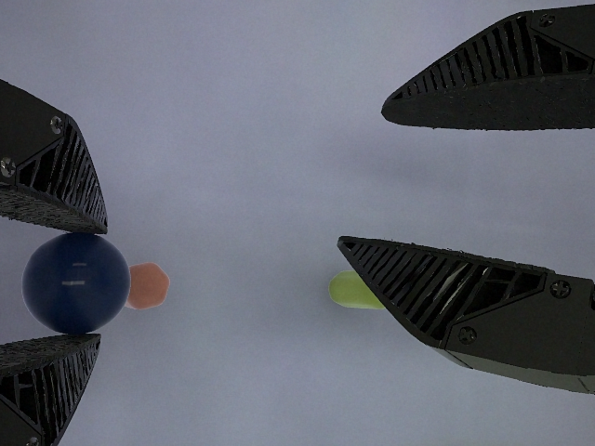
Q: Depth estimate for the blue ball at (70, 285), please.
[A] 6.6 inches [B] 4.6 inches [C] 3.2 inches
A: A
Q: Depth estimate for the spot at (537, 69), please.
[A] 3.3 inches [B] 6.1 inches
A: B
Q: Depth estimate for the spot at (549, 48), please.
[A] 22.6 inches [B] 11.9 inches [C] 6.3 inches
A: C
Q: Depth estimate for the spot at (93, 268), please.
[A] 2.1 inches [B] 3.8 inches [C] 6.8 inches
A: C
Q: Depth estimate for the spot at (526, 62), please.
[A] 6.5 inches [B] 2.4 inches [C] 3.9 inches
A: A
